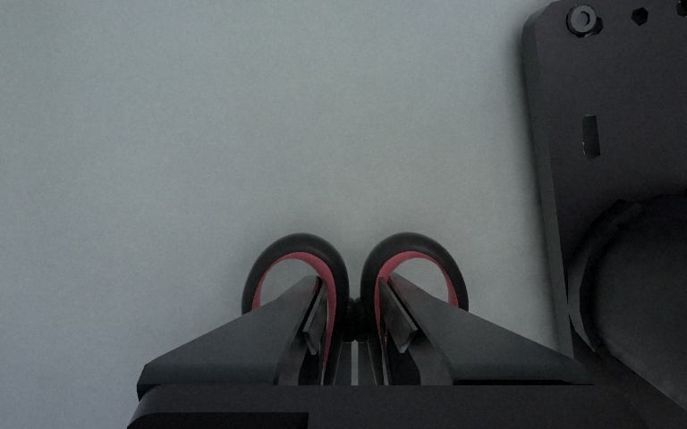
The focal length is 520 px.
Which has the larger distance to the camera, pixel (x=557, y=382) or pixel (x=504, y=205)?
pixel (x=504, y=205)
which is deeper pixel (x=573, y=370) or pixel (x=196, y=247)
pixel (x=196, y=247)
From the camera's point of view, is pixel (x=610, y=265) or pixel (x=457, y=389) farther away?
pixel (x=610, y=265)
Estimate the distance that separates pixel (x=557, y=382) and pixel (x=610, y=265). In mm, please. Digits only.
104
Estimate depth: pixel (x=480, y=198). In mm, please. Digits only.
189
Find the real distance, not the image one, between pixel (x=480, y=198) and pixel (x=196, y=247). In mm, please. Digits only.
104
